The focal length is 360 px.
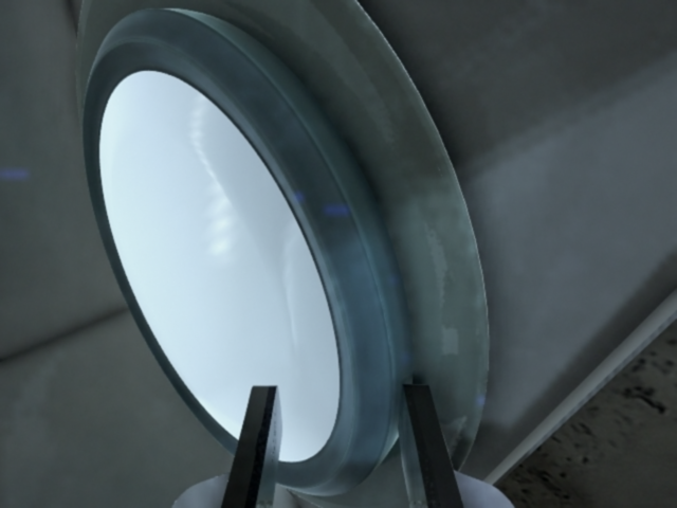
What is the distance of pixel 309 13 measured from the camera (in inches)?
3.44

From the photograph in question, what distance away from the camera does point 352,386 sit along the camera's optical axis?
0.106 m

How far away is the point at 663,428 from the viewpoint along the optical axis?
0.123 meters

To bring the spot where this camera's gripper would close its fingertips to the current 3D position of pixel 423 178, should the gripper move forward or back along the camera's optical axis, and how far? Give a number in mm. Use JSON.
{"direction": "back", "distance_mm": 25}

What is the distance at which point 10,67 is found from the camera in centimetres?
19.9

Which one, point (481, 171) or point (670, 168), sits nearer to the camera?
point (670, 168)

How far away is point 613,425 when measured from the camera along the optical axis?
134 mm

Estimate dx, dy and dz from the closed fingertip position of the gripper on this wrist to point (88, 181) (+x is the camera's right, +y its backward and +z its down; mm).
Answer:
(-144, -96, -86)

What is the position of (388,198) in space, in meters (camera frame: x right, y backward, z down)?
(0.013, -0.094, -0.015)

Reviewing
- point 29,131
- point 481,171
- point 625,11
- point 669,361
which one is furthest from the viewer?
point 29,131

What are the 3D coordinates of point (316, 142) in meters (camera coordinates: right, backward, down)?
(-0.006, -0.091, -0.028)

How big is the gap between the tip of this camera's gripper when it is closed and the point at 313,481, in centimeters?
6.1

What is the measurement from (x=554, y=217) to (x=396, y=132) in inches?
1.63

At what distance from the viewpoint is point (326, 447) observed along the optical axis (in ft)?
0.442

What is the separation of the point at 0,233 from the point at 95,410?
0.139 metres

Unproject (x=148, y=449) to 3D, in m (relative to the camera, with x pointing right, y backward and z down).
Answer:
(-0.133, -0.249, 0.136)

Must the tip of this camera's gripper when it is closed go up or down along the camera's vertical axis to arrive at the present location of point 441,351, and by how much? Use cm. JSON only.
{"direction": "up", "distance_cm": 1.8}

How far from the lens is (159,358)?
235 mm

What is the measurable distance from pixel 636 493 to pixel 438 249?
0.455 feet

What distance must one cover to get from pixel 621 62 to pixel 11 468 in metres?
0.349

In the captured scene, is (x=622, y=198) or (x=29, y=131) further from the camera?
(x=29, y=131)

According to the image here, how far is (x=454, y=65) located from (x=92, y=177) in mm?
203

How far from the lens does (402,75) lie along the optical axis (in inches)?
3.07

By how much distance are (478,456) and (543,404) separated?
0.036m

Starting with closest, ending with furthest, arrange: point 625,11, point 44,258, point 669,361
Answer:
1. point 625,11
2. point 669,361
3. point 44,258

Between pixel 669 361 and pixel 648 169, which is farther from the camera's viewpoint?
pixel 669 361

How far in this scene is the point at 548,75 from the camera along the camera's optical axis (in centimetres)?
7.4
